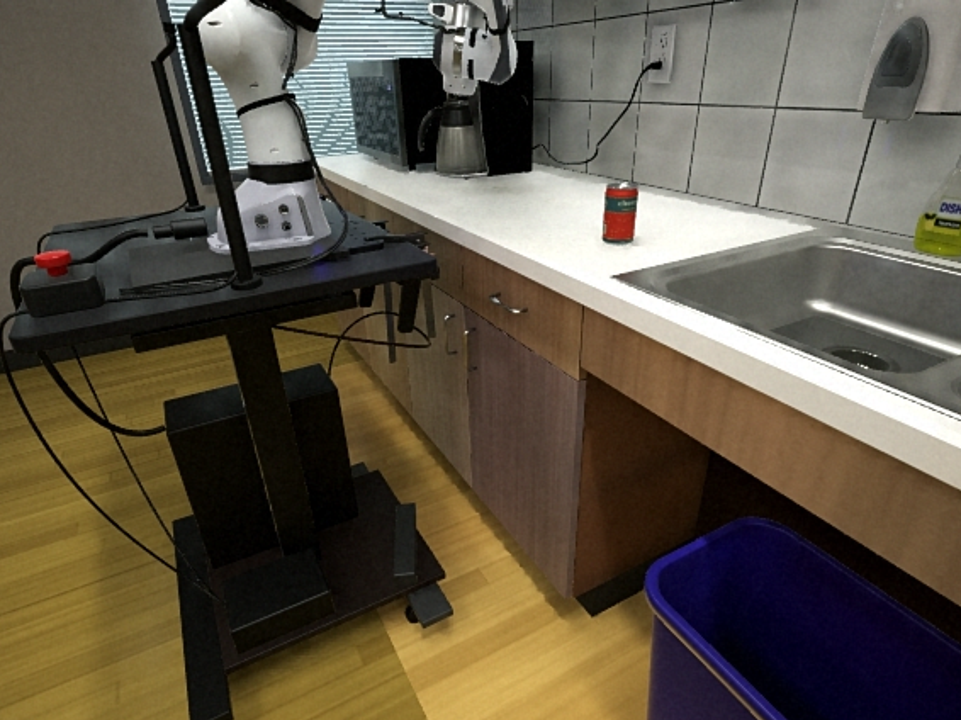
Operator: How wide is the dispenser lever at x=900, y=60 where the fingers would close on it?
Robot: Somewhere near 0.07 metres.
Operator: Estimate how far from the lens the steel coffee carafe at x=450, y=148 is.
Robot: I'd say 1.69 metres.
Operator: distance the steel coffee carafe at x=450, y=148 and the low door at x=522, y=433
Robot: Roughly 0.94 metres in a straight line.
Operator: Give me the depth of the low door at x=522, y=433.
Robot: It's 1.23 metres away.
